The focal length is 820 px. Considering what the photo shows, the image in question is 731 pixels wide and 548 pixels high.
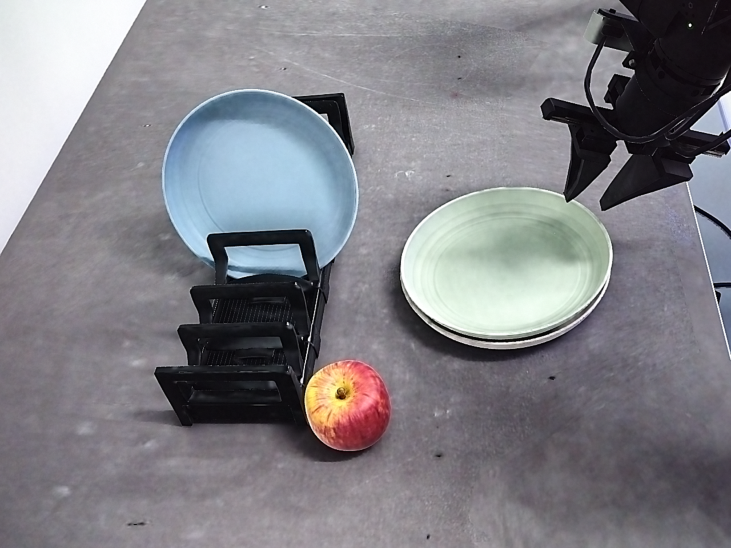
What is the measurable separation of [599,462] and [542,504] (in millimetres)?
59

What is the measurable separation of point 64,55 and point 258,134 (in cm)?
46.3

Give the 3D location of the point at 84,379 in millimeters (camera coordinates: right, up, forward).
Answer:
(-274, -103, 796)

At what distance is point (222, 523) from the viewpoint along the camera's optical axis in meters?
0.66

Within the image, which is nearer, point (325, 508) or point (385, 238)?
point (325, 508)

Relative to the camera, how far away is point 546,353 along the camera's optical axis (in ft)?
2.40

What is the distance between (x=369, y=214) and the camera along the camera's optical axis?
897mm

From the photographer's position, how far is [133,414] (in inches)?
29.76

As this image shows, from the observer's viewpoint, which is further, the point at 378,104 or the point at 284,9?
the point at 284,9

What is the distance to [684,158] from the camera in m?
0.67

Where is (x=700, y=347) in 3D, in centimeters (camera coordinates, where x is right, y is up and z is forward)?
(29.1, -6.4, 71.1)

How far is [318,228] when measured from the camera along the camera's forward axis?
82.3cm

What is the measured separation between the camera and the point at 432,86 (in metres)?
1.05

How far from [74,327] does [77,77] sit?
0.45 metres

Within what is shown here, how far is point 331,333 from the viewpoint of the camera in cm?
78.7

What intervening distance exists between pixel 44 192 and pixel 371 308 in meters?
0.48

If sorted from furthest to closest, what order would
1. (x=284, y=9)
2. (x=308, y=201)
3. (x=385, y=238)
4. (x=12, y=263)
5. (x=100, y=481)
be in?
(x=284, y=9), (x=12, y=263), (x=385, y=238), (x=308, y=201), (x=100, y=481)
